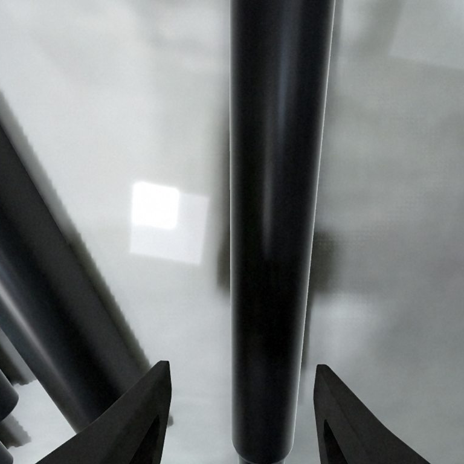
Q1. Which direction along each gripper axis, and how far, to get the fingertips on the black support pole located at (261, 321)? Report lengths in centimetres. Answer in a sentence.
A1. Relative to the jaws and in their own frame, the black support pole located at (261, 321) is 0.6 centimetres right, 1.1 centimetres up and 1.4 centimetres forward.

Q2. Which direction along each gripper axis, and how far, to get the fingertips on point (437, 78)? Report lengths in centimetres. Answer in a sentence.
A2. Relative to the jaws and in their own frame, point (437, 78) is 6.2 centimetres right, 8.5 centimetres up and 4.2 centimetres forward.

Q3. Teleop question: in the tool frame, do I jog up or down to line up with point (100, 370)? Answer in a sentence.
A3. In the gripper's frame, pointing straight at point (100, 370) requires the gripper to move down.

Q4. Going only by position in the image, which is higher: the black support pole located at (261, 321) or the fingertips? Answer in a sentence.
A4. The black support pole located at (261, 321) is higher in the image.

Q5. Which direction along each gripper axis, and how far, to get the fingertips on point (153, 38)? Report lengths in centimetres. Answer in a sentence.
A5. Relative to the jaws and in their own frame, point (153, 38) is 2.9 centimetres left, 9.7 centimetres up and 4.3 centimetres forward.

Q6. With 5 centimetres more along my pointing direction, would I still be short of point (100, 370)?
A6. no

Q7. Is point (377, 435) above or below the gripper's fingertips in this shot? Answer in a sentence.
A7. Point (377, 435) appears below the gripper's fingertips in the shot.

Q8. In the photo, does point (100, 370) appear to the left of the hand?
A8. yes

